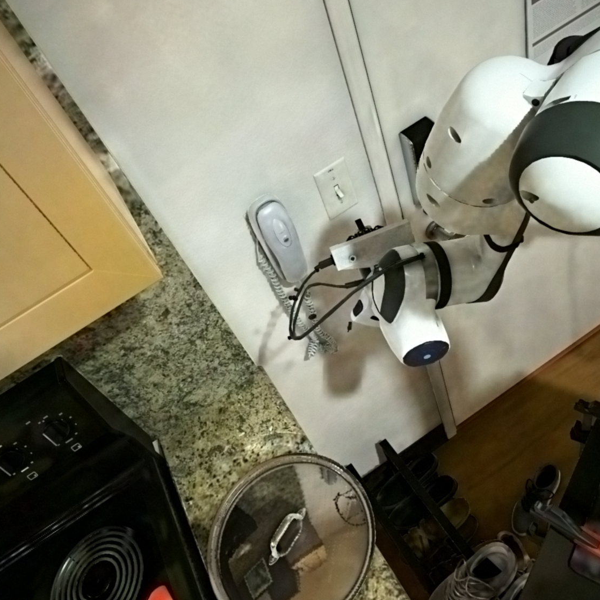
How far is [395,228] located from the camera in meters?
0.859

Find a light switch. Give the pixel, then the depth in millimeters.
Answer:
(335, 171), 1054 millimeters

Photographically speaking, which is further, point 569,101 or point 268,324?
point 268,324

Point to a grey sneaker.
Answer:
(452,597)

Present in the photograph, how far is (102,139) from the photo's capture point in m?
0.827

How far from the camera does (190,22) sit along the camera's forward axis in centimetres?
79.4

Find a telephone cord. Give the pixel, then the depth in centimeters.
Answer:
(314, 348), 126.7 centimeters

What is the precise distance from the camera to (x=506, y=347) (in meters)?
1.760

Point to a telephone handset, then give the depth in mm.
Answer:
[274, 231], 974 mm

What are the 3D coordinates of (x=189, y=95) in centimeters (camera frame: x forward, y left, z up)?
(85.1, 17.3, 31.9)

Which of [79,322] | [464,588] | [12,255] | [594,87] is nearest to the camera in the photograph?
[594,87]

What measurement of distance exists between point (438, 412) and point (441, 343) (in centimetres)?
107.9

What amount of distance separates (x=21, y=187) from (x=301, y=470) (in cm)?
73.9

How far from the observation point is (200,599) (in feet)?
2.914

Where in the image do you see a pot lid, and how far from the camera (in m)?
(265, 552), 0.951 m

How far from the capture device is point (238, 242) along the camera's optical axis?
3.436 feet

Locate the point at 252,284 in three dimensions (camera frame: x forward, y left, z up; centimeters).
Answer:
(112.1, 9.9, 3.1)

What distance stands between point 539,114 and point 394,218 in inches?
31.40

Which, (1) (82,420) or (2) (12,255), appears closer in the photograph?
(2) (12,255)

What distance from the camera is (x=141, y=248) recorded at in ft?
1.970

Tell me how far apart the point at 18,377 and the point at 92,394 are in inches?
5.05

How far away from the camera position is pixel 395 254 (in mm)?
764
